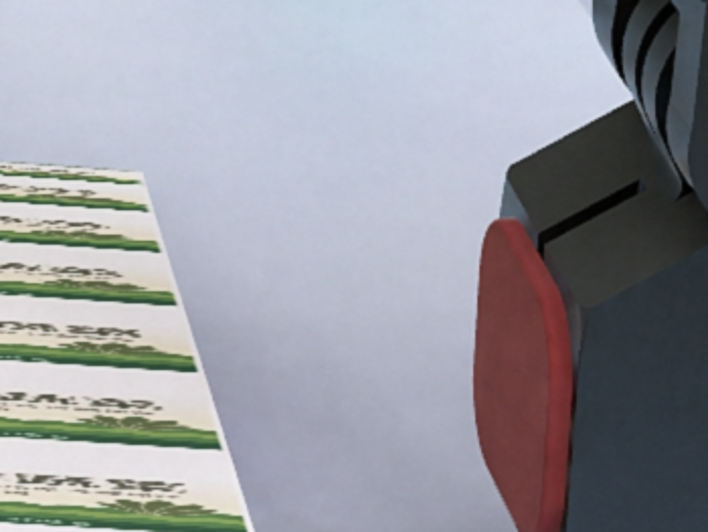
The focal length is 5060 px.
Q: From this vantage point, how far off is the spot at <233, 152>? (in centimeters) Answer in a sentence.
A: The depth of the spot at <233, 152> is 70.4 cm.
Q: From this vantage point, how far off is the spot at <15, 67>? (in centimeters) Answer in a sentence.
A: The depth of the spot at <15, 67> is 72.1 cm.
Q: From this vantage point, how far off is the spot at <223, 183>? (in centimeters) Answer in a sentence.
A: The depth of the spot at <223, 183> is 69.3 cm.
Q: From this vantage point, how far off is the spot at <514, 49>? (in centimeters) Answer in a sentence.
A: The depth of the spot at <514, 49> is 75.8 cm.
